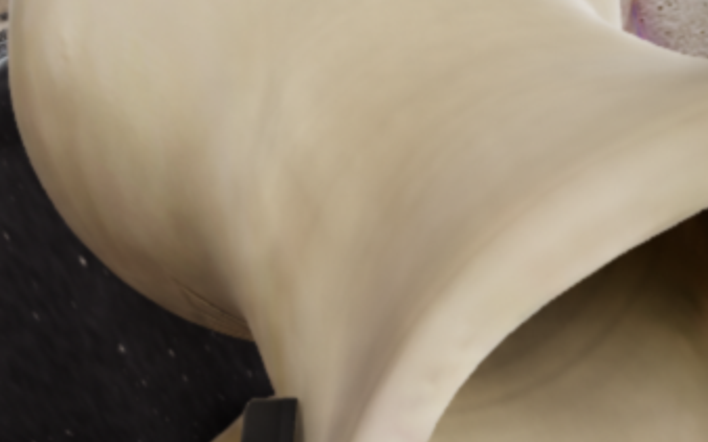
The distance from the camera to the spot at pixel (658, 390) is 17.8 cm.
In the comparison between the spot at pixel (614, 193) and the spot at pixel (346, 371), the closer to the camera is the spot at pixel (614, 193).
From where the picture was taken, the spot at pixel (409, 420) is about 8.4 cm away.
